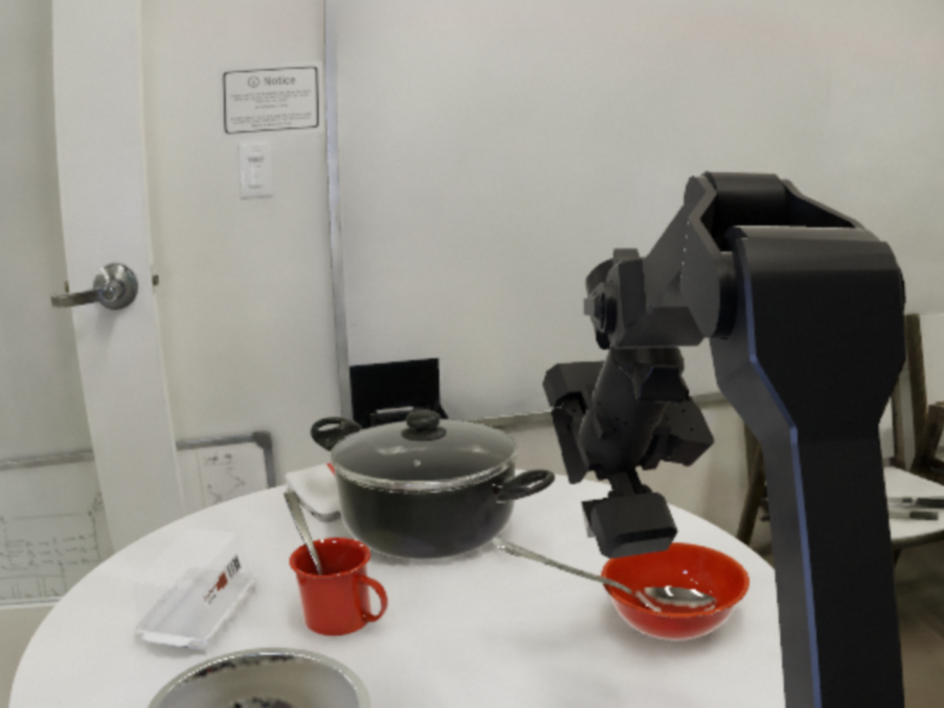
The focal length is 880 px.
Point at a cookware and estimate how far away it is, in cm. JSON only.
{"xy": [416, 441], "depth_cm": 110.6}
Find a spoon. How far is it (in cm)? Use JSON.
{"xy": [664, 596], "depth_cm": 98.7}
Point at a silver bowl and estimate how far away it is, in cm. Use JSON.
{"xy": [216, 693], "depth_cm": 73.6}
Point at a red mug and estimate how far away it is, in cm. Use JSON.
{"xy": [324, 595], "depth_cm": 90.0}
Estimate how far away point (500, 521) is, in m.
1.119
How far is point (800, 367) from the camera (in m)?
0.325
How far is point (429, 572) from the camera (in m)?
1.064
